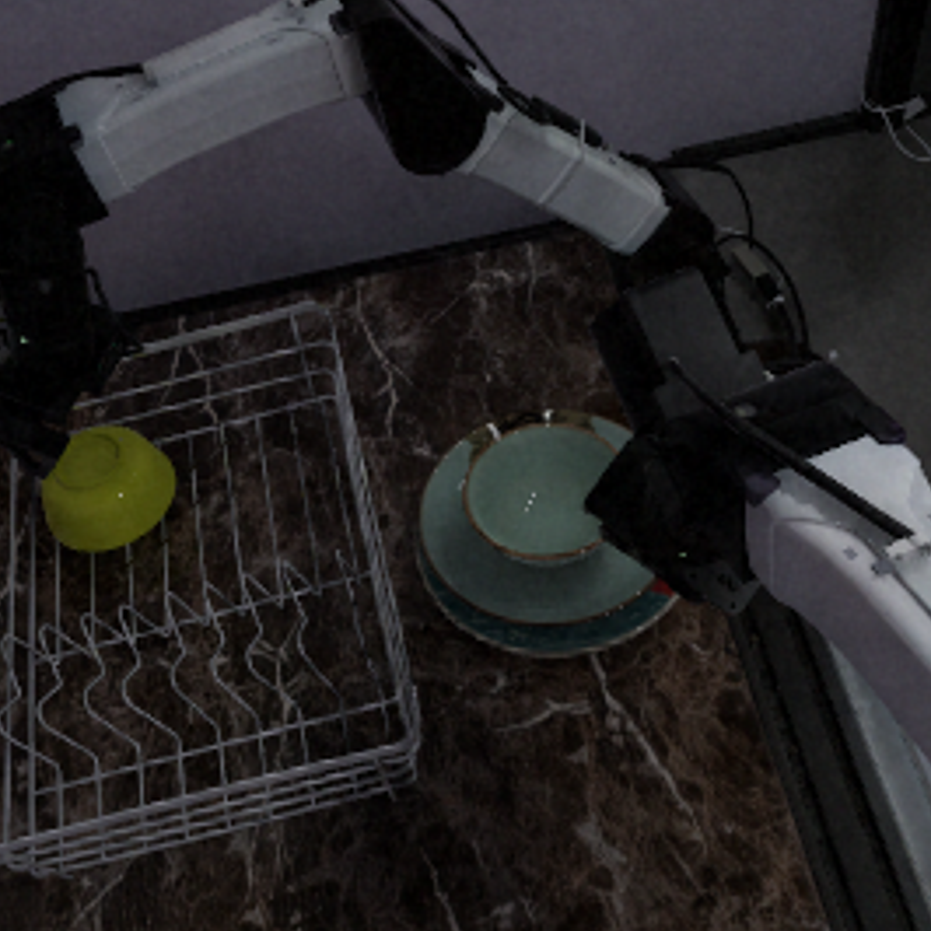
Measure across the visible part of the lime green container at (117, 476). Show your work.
Real size: about 10.7 cm
Edges: (70, 548), (143, 438)
Apparent size = sqrt((143 - 70)^2 + (548 - 438)^2) = 132 px
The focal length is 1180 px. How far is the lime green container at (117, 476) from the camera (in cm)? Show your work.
Depth = focal length * real size / apparent size = 1180 * 10.7 / 132 = 95.7 cm
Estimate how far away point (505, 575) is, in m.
0.895
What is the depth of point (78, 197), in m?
0.709
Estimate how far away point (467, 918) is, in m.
0.766
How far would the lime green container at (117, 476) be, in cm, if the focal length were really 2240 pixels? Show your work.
Depth = focal length * real size / apparent size = 2240 * 10.7 / 132 = 181.6 cm
